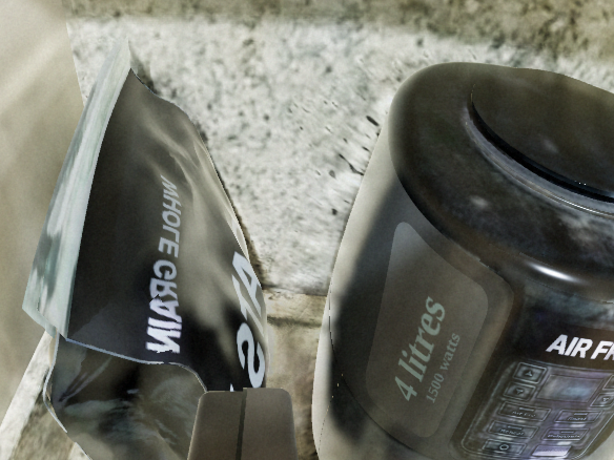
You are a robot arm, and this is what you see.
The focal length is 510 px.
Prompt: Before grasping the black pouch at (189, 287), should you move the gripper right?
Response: no

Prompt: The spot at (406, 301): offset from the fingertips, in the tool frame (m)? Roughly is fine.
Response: Right by 0.08 m, down by 0.02 m, forward by 0.18 m.

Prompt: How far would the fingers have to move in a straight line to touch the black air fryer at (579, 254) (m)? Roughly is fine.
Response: About 0.19 m.

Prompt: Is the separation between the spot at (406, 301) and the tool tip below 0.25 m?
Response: yes

